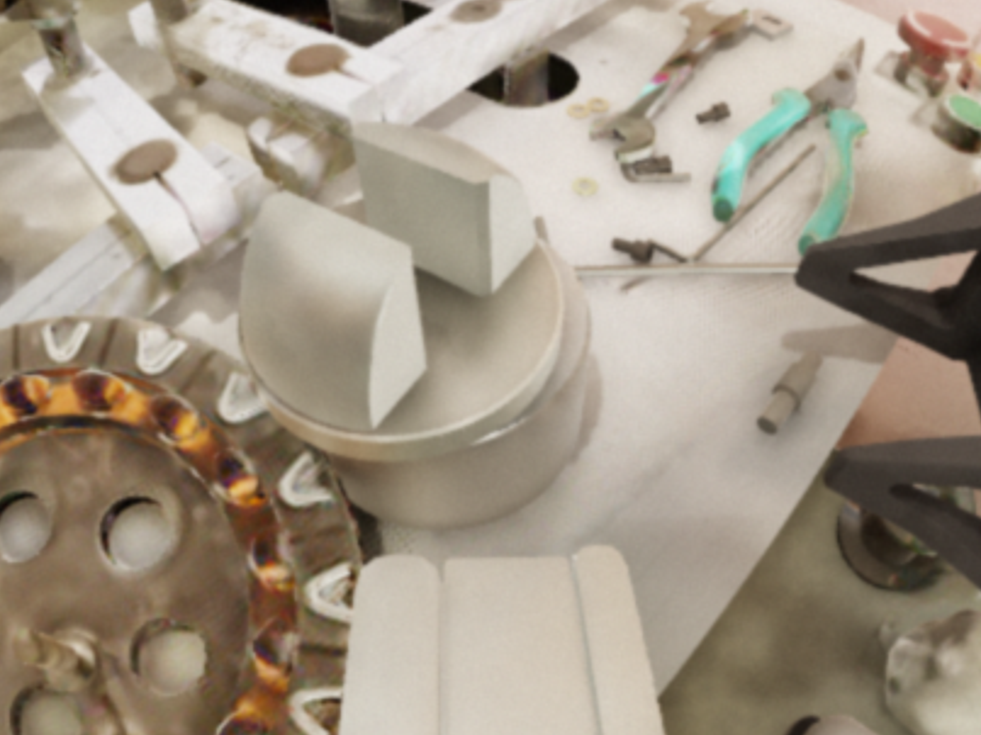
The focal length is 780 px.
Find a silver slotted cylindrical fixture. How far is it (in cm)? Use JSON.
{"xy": [407, 329], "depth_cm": 16.0}
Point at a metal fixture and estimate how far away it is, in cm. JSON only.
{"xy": [322, 74], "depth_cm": 24.9}
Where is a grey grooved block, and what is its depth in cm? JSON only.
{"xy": [531, 655], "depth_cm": 9.2}
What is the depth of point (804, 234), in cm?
26.0
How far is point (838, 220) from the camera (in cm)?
26.3
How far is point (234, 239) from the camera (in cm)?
26.0
